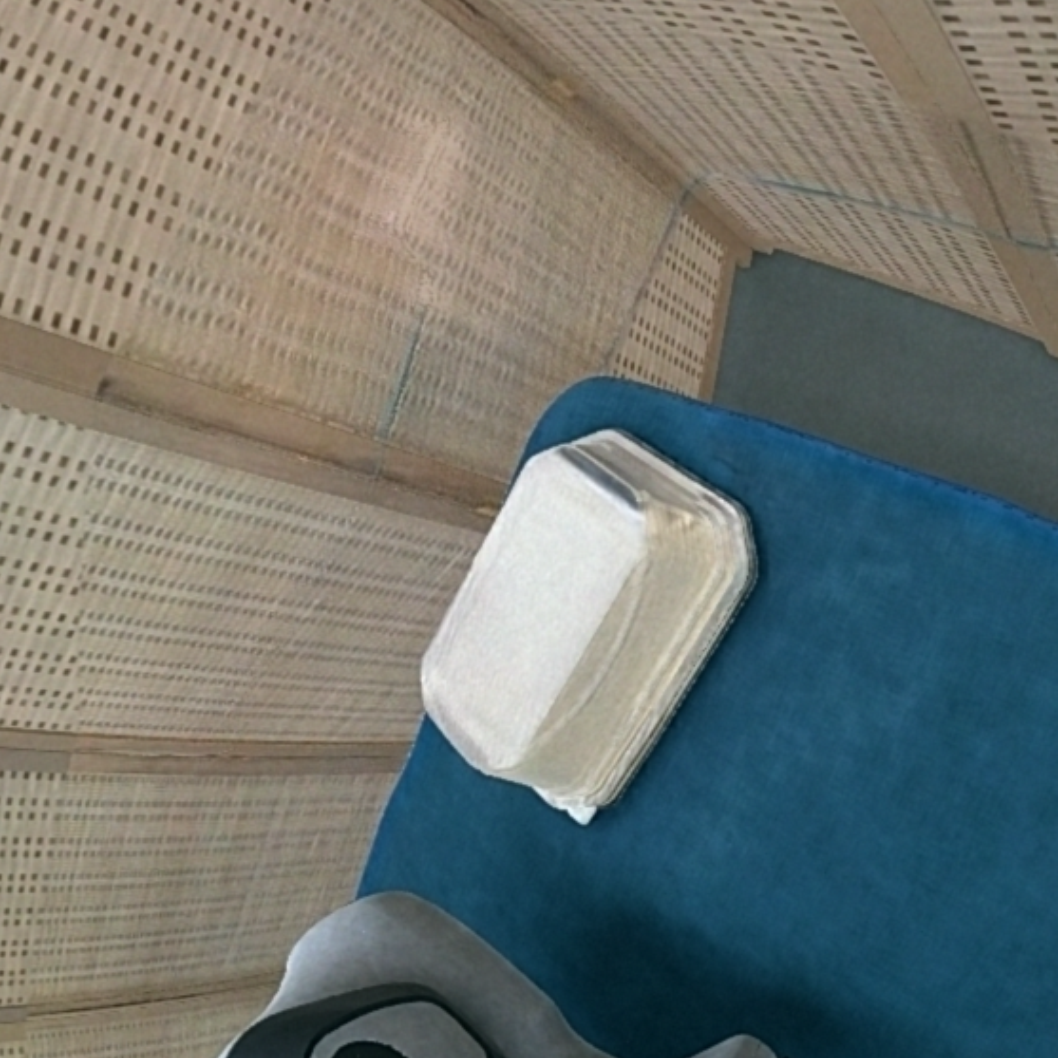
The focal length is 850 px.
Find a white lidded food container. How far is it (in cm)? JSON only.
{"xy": [625, 633], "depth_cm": 37.6}
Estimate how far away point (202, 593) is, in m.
0.767
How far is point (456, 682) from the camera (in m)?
0.407
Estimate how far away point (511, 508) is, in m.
0.411
